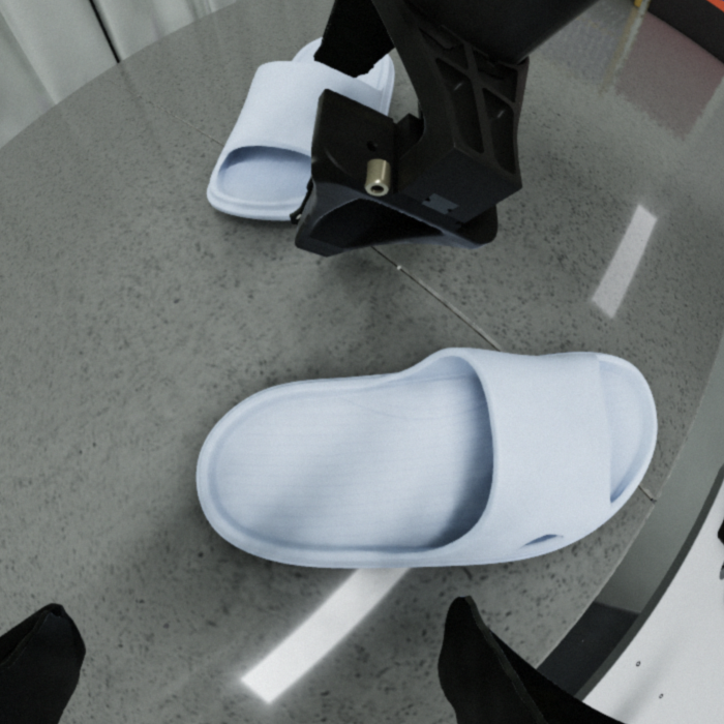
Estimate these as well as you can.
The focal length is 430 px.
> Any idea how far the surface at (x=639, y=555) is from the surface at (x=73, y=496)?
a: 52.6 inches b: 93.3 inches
a
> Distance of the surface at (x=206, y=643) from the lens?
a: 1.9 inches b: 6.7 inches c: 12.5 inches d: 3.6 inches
b
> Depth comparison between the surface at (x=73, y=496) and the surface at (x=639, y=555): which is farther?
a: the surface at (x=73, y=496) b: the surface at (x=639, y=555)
b
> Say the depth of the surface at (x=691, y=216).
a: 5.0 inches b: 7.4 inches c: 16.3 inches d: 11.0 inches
d
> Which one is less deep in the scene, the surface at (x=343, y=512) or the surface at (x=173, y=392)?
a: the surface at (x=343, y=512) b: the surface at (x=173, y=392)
a
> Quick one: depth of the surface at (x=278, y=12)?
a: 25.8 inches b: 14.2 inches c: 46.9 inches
b
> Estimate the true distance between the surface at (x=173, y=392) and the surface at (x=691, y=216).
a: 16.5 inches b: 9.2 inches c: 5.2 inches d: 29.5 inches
a
